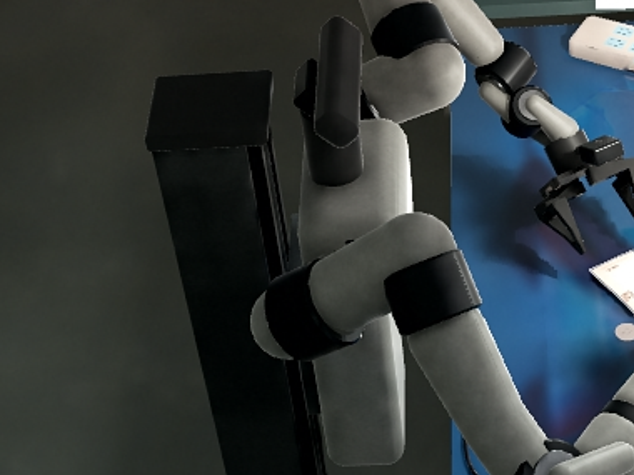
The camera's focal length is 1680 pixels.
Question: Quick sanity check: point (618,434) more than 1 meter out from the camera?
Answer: yes

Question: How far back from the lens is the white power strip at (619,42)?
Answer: 2.49 meters

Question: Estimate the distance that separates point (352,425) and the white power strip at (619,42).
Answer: 0.83 meters

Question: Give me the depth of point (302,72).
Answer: 1.74 meters

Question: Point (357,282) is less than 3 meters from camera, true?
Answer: yes

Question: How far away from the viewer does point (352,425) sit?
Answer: 1.98 meters

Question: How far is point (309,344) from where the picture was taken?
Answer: 1.72 meters

